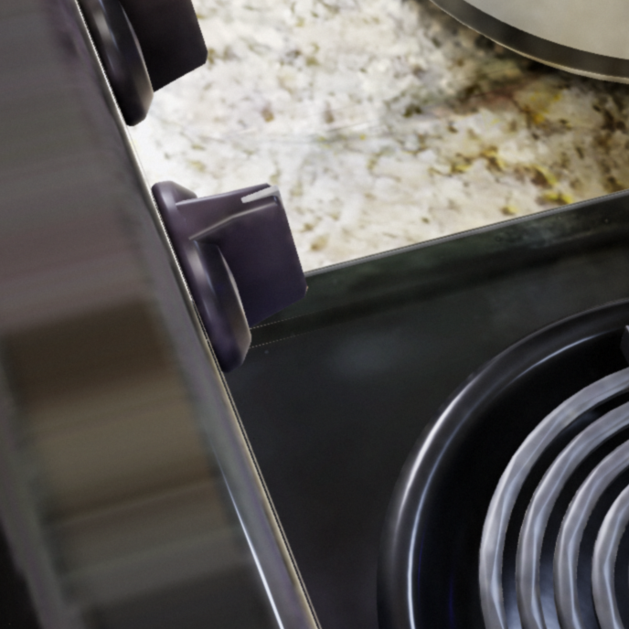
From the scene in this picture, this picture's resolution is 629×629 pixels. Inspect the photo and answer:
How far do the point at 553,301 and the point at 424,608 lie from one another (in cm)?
12.8

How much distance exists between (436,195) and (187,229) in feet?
1.284

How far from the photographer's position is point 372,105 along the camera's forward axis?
0.844 m

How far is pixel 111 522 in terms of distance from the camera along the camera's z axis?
34.4 centimetres

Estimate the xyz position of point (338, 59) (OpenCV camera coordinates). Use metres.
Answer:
(0.010, -0.104, 0.857)

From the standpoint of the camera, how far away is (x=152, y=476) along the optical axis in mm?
349

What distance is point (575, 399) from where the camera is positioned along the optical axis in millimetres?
689

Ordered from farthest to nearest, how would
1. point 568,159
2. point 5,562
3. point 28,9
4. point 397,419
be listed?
point 568,159 > point 397,419 > point 28,9 > point 5,562

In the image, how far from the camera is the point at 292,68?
85.3 centimetres

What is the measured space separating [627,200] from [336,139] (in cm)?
13.5

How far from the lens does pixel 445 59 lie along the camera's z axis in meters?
0.860

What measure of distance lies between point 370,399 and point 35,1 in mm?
316

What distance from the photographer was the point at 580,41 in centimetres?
82.0

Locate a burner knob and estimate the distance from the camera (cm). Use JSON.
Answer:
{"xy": [237, 237], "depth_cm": 44.2}

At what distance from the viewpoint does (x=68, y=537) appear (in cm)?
34.2

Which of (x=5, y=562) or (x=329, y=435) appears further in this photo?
(x=329, y=435)

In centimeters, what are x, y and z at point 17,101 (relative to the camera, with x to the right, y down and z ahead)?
(-5.6, -4.0, 39.3)

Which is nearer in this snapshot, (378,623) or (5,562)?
(5,562)
